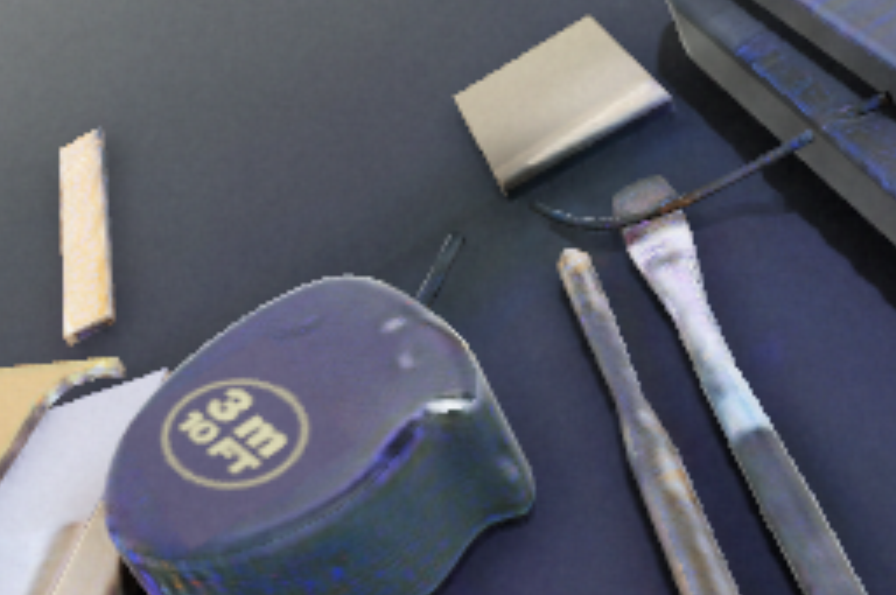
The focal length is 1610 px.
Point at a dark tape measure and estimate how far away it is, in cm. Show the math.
Position in the image: (393, 428)
Edges: (145, 591), (475, 360)
Span in the image = √((475 − 145)² + (591 − 360)²) = 403 px
True span ≈ 5.8 cm
Distance from the camera = focal length × true span / span in the image = 1610 × 5.8 / 403 = 23.2 cm
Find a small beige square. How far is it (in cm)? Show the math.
Position in the image: (575, 78)
Edges: (480, 148), (636, 60)
Span in the image = √((636 − 480)² + (148 − 60)²) = 179 px
True span ≈ 3.5 cm
Distance from the camera = focal length × true span / span in the image = 1610 × 3.5 / 179 = 31.5 cm
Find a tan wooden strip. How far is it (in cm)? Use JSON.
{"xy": [78, 232], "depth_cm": 37.1}
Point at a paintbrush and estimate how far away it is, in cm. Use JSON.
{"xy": [680, 274], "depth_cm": 25.8}
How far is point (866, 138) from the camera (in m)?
0.24
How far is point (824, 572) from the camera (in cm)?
19.8
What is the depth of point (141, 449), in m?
0.25
